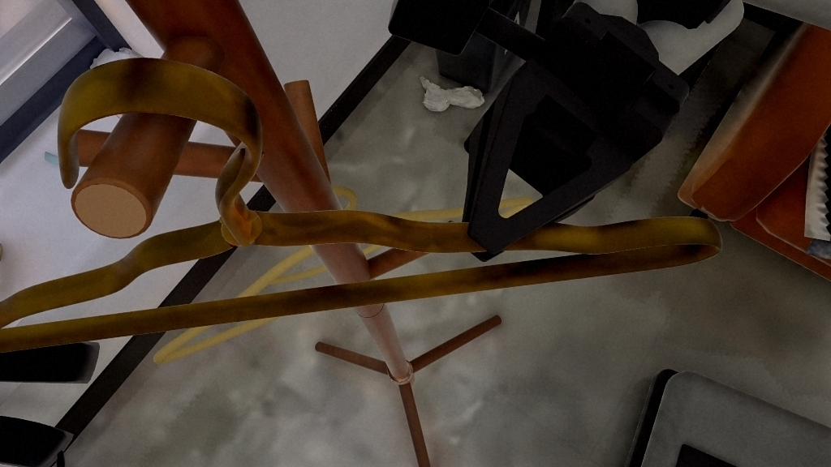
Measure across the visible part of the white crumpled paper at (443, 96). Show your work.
Actual span ≈ 14.7 cm
Endpoints: (424, 93), (481, 104)
Apparent span = √((481 − 424)² + (104 − 93)²) = 58 px
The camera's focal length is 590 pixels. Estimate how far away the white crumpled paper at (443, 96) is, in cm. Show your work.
Depth = focal length × actual span ÷ apparent span = 590 × 14.7 ÷ 58 = 149.5 cm
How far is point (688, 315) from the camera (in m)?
1.290
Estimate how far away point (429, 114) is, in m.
1.514
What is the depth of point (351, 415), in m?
1.256
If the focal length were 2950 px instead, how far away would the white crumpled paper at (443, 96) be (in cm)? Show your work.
Depth = focal length × actual span ÷ apparent span = 2950 × 14.7 ÷ 58 = 747.7 cm
